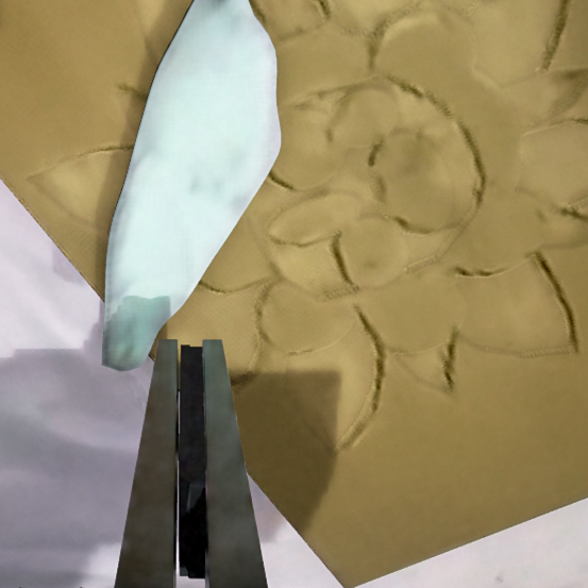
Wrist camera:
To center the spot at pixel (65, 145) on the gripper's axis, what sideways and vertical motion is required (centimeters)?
left 3.5 cm; up 2.6 cm
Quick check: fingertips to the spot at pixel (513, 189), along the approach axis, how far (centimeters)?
roughly 8.0 cm
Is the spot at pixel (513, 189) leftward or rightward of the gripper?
right
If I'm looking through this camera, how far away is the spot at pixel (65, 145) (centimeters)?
roughly 23.5 cm
